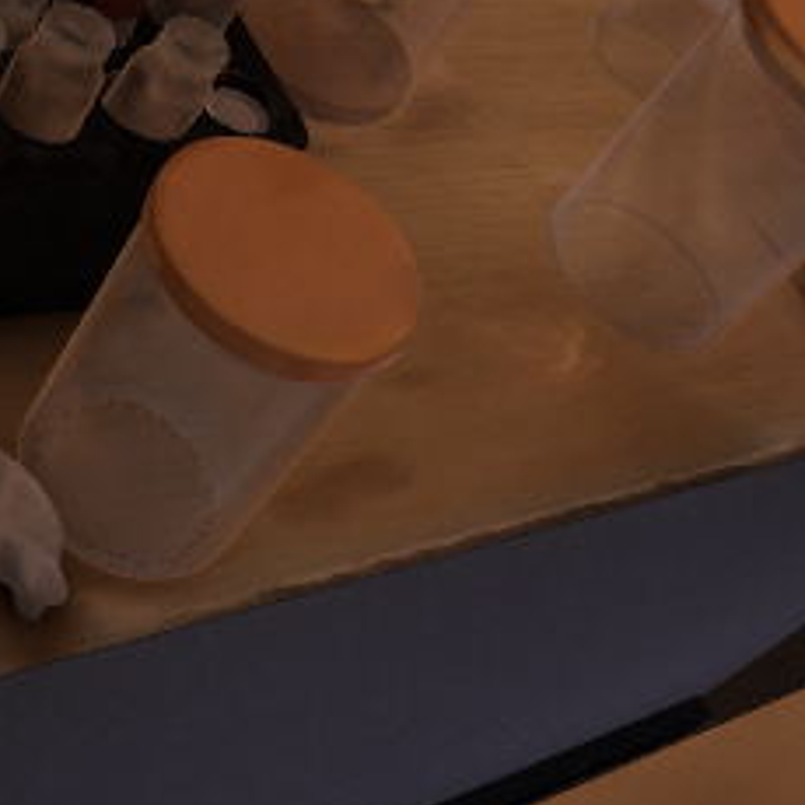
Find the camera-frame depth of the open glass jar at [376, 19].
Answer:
roughly 25.7 in
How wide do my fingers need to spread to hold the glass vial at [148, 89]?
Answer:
roughly 1.2 in
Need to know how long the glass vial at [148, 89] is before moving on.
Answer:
roughly 1.7 in
